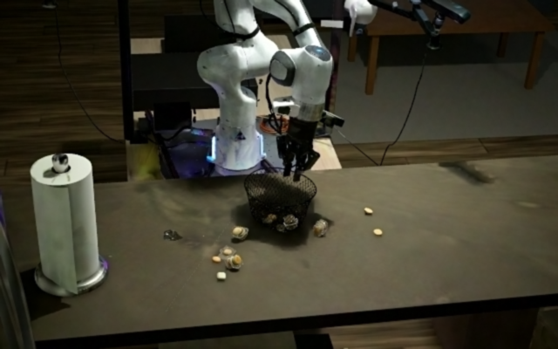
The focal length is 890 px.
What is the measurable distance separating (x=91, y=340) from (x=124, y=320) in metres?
0.09

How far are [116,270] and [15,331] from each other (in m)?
0.94

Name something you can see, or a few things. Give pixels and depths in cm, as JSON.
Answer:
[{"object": "silver paper towel holder", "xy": [91, 282], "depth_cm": 214.4}, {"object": "white paper towel roll", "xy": [57, 223], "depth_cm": 202.4}]

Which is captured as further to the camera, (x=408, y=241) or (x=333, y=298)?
(x=408, y=241)

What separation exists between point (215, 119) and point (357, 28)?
612 millimetres

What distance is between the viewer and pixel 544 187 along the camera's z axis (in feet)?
8.65

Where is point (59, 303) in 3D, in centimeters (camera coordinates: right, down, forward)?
(-52.0, 30.5, 210.3)

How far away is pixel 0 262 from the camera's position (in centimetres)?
150.9

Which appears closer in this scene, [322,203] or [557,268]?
[557,268]

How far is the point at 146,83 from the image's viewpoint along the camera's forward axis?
10.205ft

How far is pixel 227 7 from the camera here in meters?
2.51

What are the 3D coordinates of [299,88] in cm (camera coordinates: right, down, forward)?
(5.2, -21.6, 223.2)

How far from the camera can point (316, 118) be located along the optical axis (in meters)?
2.26

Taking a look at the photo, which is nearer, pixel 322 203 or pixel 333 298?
pixel 333 298

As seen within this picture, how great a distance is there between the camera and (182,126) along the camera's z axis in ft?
9.15

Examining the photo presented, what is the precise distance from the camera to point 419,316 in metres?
2.17

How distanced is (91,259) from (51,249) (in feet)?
0.35

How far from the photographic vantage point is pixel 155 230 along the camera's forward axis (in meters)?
2.37
